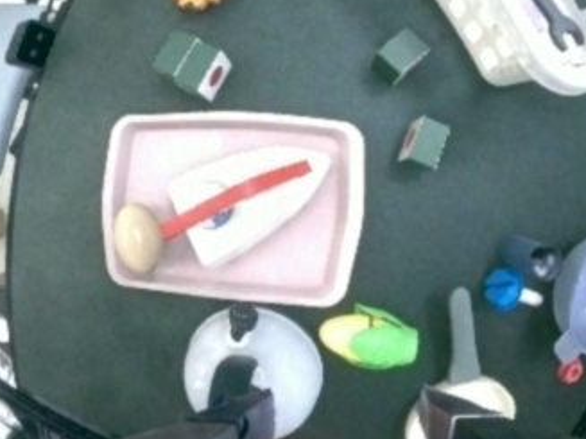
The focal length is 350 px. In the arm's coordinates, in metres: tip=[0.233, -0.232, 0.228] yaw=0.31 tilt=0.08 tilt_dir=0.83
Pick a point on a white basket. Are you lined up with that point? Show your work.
White basket: pixel (508, 33)
Going straight down, the gripper lands at: (328, 265)
Offset right in the picture ≈ 0.102 m
Offset up in the picture ≈ 0.163 m
Picture right, in the arm's axes = (cos(yaw), sin(yaw)) = (cos(0.31), sin(0.31)) = (0.952, 0.305)
Picture up, in the arm's axes = (-sin(yaw), cos(yaw)) = (-0.305, 0.952)
Move = offset right * picture right + offset up * picture up = 0.102 * (0.952, 0.305) + 0.163 * (-0.305, 0.952) = (0.047, 0.186) m
New position = tip + move = (0.233, -0.232) + (0.047, 0.186) = (0.280, -0.046) m
Length of the move = sqrt(0.047^2 + 0.186^2) = 0.192 m
Lined up (within 0.02 m)? 0.192 >= 0.02, so no
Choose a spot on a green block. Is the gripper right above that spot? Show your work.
Green block: pixel (423, 154)
Going straight down, the gripper lands at: (328, 265)
Offset right in the picture ≈ 0.067 m
Offset up in the picture ≈ 0.089 m
Picture right, in the arm's axes = (cos(yaw), sin(yaw)) = (cos(0.31), sin(0.31)) = (0.952, 0.305)
Picture up, in the arm's axes = (-sin(yaw), cos(yaw)) = (-0.305, 0.952)
Move = offset right * picture right + offset up * picture up = 0.067 * (0.952, 0.305) + 0.089 * (-0.305, 0.952) = (0.037, 0.105) m
New position = tip + move = (0.233, -0.232) + (0.037, 0.105) = (0.270, -0.127) m
Length of the move = sqrt(0.037^2 + 0.105^2) = 0.111 m
Lined up (within 0.02 m)? 0.111 >= 0.02, so no
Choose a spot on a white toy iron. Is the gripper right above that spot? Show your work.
White toy iron: pixel (232, 203)
Going straight down, the gripper lands at: (328, 265)
Offset right in the picture ≈ -0.059 m
Offset up in the picture ≈ 0.056 m
Picture right, in the arm's axes = (cos(yaw), sin(yaw)) = (cos(0.31), sin(0.31)) = (0.952, 0.305)
Picture up, in the arm's axes = (-sin(yaw), cos(yaw)) = (-0.305, 0.952)
Move = offset right * picture right + offset up * picture up = -0.059 * (0.952, 0.305) + 0.056 * (-0.305, 0.952) = (-0.073, 0.035) m
New position = tip + move = (0.233, -0.232) + (-0.073, 0.035) = (0.160, -0.197) m
Length of the move = sqrt((-0.073)^2 + 0.035^2) = 0.081 m
Lined up (within 0.02 m)? 0.081 >= 0.02, so no
